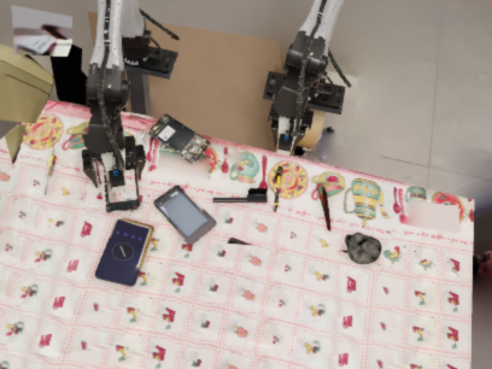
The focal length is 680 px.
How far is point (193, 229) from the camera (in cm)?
157.6
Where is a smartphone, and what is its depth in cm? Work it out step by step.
Pixel: (136, 239)
Edge pixels: (113, 283), (135, 220)
Size in pixels = sqrt((135 - 113)**2 + (283 - 220)**2) = 67 px
Actual size ~ 15.0 cm
Depth = focal length * actual size / size in pixels = 680 * 15.0 / 67 = 152.2 cm
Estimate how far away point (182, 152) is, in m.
1.68
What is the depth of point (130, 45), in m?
1.70
